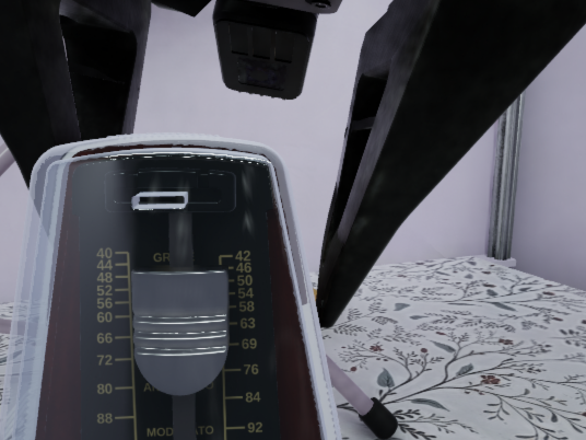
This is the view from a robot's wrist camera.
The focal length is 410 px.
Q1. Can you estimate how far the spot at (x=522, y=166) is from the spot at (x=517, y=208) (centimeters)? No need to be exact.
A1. My estimate is 8 centimetres.

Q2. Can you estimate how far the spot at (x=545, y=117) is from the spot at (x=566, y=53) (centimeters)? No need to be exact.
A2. My estimate is 10 centimetres.

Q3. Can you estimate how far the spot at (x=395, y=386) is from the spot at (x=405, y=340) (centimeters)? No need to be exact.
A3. My estimate is 9 centimetres.

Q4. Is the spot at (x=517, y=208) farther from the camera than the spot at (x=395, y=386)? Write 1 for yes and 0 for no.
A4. 1

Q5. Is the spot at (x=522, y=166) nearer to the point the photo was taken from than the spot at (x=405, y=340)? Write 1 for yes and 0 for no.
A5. 0

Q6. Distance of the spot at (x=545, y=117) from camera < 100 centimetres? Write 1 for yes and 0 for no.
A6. 1

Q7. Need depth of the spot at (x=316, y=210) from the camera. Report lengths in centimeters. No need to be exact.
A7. Close to 72 centimetres.

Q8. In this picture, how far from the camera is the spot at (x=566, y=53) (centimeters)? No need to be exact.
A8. 69 centimetres.

